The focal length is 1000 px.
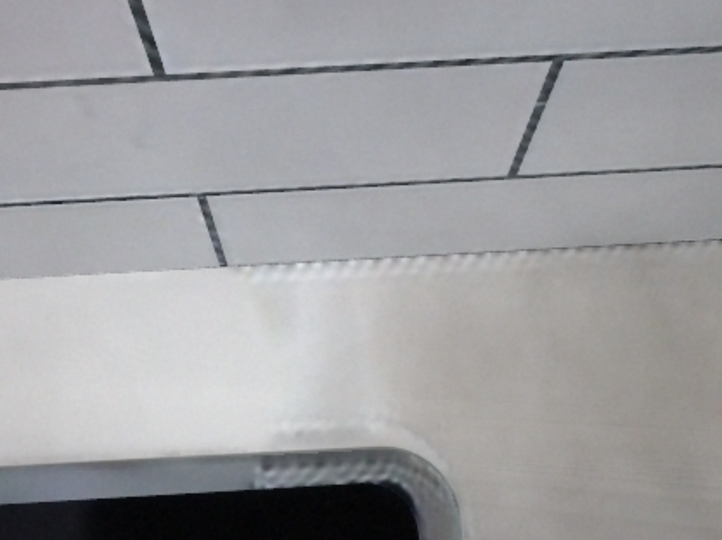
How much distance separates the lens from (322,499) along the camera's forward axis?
175mm

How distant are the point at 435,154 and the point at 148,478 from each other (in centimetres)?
7.7

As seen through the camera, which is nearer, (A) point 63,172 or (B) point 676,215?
(A) point 63,172

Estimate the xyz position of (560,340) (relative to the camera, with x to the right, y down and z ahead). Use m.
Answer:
(0.038, 0.013, 0.189)

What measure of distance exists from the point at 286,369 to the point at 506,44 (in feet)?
0.281

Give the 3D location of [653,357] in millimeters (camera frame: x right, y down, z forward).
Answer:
(55, 16, 189)

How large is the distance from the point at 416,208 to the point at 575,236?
0.120ft

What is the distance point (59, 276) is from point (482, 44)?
0.105 metres

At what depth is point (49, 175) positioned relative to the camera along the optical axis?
0.147m

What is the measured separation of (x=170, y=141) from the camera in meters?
0.139

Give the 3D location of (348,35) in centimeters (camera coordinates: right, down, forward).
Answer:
(-0.1, -2.7, 11.6)

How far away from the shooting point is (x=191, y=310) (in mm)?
189

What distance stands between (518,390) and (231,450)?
2.13 inches

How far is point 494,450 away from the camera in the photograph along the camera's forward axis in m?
0.182

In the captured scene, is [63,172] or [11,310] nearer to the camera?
[63,172]

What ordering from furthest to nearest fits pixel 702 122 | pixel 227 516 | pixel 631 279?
pixel 631 279 → pixel 227 516 → pixel 702 122

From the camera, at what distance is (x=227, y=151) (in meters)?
0.144

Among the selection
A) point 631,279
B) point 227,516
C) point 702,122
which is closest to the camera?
point 702,122

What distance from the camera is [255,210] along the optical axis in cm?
16.6

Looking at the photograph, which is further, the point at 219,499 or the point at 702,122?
the point at 219,499

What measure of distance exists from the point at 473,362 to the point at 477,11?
0.288ft

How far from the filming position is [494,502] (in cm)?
17.9

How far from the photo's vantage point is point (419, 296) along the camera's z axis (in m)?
0.191
